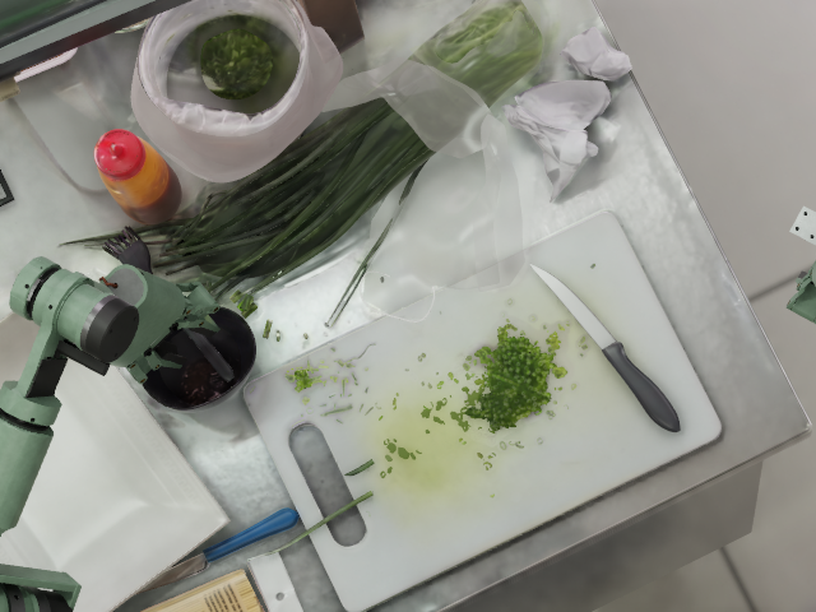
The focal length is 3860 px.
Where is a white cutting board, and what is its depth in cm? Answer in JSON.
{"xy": [488, 505], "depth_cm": 373.5}
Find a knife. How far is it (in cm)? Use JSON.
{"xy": [598, 332], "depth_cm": 376.0}
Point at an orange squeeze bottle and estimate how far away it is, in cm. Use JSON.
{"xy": [145, 190], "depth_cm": 367.4}
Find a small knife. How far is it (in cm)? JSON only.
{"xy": [247, 536], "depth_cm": 373.8}
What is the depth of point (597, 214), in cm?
378.9
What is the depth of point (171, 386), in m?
3.766
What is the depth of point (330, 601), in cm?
373.2
